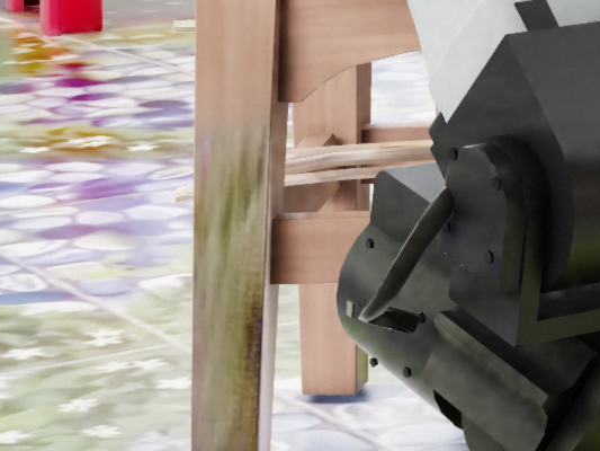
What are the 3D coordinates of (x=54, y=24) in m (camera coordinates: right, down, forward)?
(-0.245, -0.200, 2.732)

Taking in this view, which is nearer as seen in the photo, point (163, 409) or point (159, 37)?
point (163, 409)

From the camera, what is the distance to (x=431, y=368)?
0.825 m

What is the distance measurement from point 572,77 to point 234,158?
388 millimetres

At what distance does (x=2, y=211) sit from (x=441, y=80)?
3.664 ft

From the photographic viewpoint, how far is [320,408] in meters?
1.360

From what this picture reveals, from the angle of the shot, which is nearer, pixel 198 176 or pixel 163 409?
pixel 198 176

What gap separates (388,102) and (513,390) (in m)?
1.458

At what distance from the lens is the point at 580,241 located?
0.745 meters

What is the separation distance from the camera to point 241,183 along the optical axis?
1133mm

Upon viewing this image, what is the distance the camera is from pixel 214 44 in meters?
1.126

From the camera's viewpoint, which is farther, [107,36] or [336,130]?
[107,36]

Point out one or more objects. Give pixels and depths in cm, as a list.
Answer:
- split firewood strip [337,158]: 122.2 cm

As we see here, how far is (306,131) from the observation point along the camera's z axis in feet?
4.373

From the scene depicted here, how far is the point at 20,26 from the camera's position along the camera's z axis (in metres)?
2.822

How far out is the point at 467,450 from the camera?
127.4 centimetres

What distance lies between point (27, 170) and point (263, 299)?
0.910m

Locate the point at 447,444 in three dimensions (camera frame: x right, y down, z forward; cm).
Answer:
(6.9, 10.3, 128.5)
